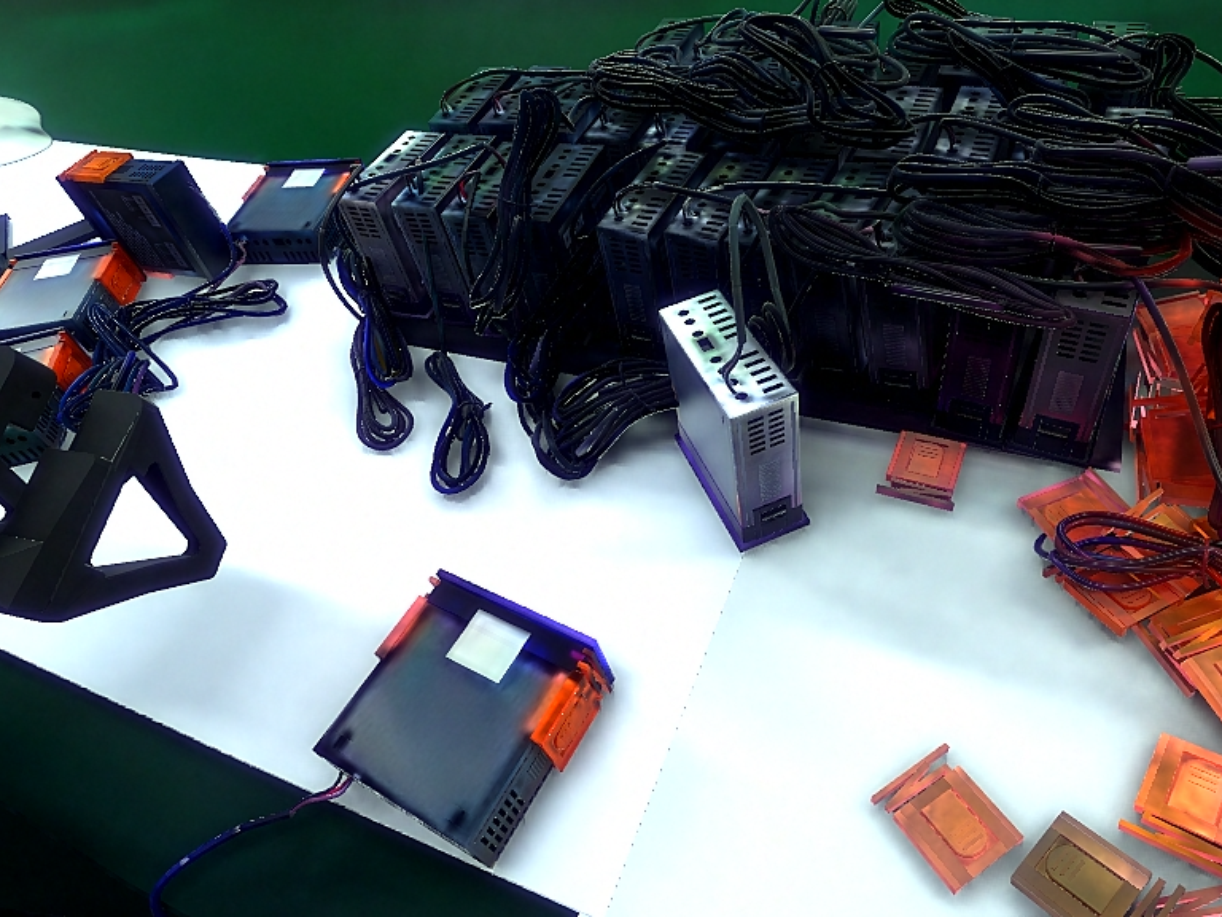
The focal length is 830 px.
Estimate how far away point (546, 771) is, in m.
0.30
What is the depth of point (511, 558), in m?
0.37
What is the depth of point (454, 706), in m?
0.30
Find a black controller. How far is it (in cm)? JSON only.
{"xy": [490, 672], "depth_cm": 30.3}
